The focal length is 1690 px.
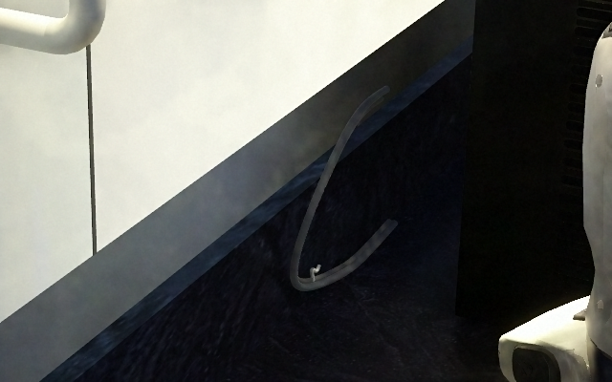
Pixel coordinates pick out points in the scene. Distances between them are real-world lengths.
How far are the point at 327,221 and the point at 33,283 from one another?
0.989 m

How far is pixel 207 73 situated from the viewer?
19.60 inches

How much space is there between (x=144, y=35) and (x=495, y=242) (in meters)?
0.907

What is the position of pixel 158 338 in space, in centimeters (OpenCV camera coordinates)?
(-10.3, 10.3, 117.8)

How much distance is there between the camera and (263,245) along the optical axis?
51.56 inches

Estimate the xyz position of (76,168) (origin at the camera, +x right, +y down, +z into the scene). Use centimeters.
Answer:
(-6.0, -0.6, 44.1)

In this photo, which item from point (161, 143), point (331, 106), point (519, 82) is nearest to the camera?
point (161, 143)

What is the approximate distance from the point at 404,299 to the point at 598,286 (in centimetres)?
79.4

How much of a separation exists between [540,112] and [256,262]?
0.245 m

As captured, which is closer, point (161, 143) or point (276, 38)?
point (161, 143)

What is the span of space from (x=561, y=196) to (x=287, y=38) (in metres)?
0.785

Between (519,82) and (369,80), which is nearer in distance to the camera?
(519,82)

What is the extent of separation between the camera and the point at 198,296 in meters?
1.223

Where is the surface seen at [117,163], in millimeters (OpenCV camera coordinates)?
(-51, -7, 460)

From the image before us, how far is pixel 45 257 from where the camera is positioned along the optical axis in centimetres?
43.6

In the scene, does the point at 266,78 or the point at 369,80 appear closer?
the point at 266,78

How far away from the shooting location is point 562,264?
132.2 cm

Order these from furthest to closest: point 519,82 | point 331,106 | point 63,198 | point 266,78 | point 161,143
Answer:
point 331,106 > point 519,82 > point 266,78 > point 161,143 > point 63,198

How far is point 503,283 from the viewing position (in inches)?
53.24

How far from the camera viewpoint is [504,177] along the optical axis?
1.317 m

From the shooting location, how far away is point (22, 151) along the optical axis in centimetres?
41.6

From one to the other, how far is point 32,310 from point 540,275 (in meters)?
0.451

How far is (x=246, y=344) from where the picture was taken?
1.317 m
